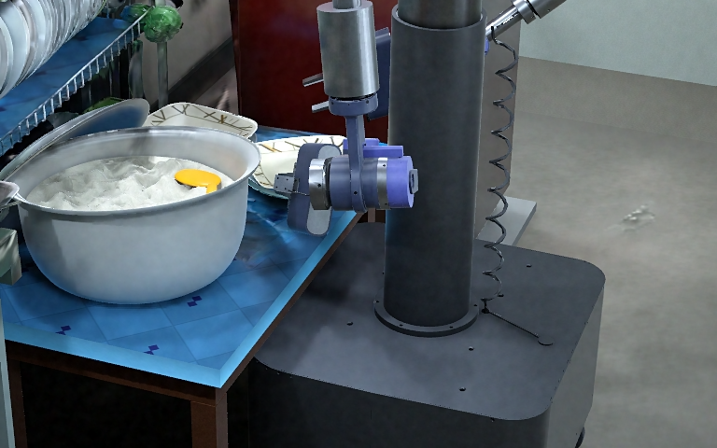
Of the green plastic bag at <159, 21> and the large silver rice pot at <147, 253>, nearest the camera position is the large silver rice pot.
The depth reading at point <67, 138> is 9.9 ft.
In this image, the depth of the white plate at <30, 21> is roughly 10.0 ft.
